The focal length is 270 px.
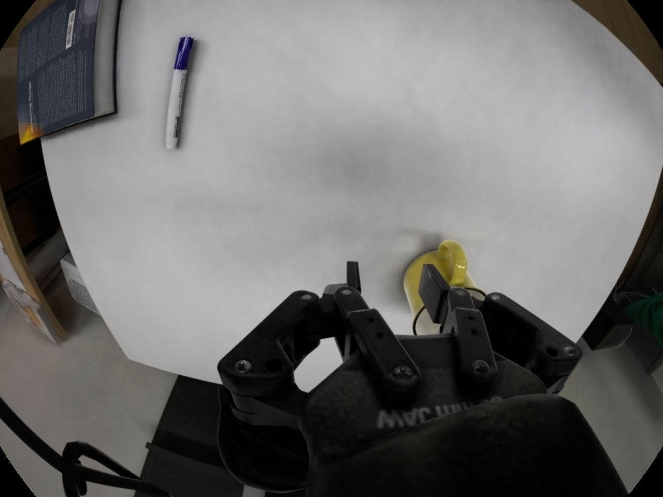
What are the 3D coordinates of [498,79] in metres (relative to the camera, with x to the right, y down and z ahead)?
(0.187, -0.189, 0.214)

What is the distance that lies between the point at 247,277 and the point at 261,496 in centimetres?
67.3

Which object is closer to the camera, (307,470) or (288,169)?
(288,169)

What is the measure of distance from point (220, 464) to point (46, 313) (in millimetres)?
908

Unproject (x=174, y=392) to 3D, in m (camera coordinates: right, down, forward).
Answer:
(-0.541, 0.498, 0.714)

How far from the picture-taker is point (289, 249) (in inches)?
13.22

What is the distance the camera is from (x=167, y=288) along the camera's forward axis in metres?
0.381

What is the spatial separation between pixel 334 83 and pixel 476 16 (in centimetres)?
18.3

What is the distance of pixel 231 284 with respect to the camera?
0.369m

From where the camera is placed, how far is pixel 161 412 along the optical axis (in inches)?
25.40

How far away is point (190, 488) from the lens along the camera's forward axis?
0.457 m

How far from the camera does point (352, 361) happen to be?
8.1 centimetres

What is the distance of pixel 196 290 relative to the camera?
0.380 metres

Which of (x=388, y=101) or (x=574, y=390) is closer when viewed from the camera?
(x=388, y=101)

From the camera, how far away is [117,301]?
410 millimetres

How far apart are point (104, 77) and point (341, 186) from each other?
33.5cm

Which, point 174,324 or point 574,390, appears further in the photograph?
point 574,390
